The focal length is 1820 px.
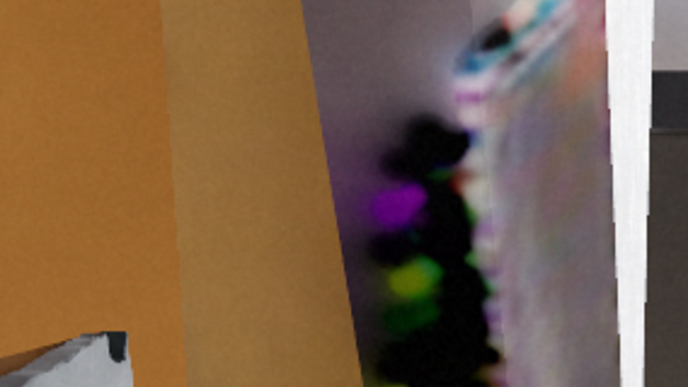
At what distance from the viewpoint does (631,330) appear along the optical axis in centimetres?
18.5

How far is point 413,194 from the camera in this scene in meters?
0.15

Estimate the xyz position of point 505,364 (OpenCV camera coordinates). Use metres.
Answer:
(0.014, 0.015, 0.160)

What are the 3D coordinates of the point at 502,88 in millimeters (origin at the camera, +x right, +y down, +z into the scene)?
(13, -8, 144)

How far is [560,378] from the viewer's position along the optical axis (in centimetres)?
16.5

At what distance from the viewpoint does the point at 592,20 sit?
0.479 feet

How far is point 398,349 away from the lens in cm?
16.0

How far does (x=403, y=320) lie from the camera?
6.22 inches

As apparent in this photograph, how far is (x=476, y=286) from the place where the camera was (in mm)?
155

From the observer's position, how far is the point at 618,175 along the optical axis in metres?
0.16

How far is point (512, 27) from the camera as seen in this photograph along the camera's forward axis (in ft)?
0.47

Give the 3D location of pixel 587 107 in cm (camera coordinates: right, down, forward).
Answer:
(2.0, -0.7, 15.0)
